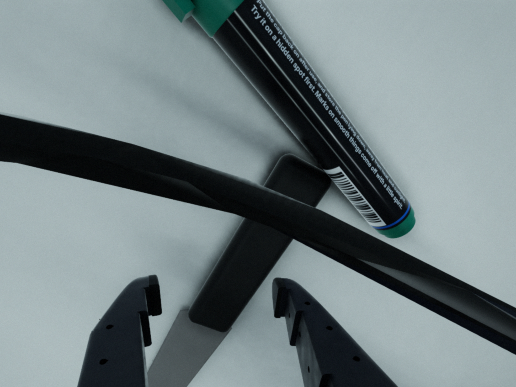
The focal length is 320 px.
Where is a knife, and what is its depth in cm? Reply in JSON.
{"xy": [231, 290], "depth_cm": 13.7}
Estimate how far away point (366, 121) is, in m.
0.114
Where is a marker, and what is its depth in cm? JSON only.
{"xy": [328, 145], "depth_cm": 10.1}
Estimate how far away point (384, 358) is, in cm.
17.6
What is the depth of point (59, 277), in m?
0.143
